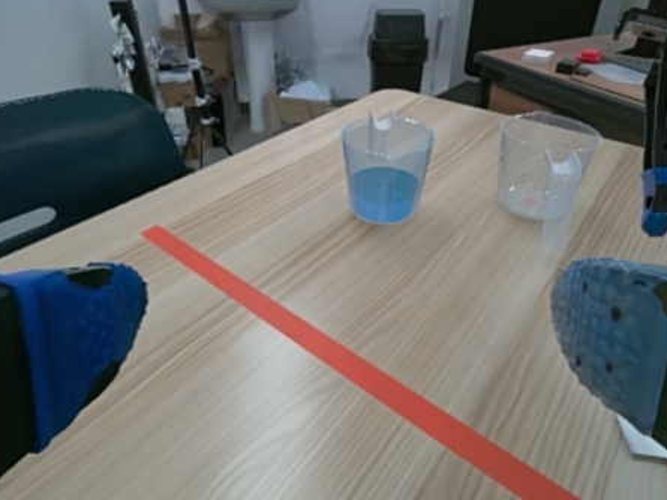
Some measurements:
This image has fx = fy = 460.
**Question:** how far r the fingers from the clear measuring cup at (558,165)
1) 0.13 m
2) 0.22 m
3) 0.38 m
4) 0.64 m
**Answer:** 3)

**Question:** For alignment with the spot at pixel (610,241), is a rightward move of the end effector required?
1) Yes
2) No
**Answer:** 1)

**Question:** How far should you strafe to line up with the spot at pixel (538,389)?
1) right 0.13 m
2) left 0.13 m
**Answer:** 1)

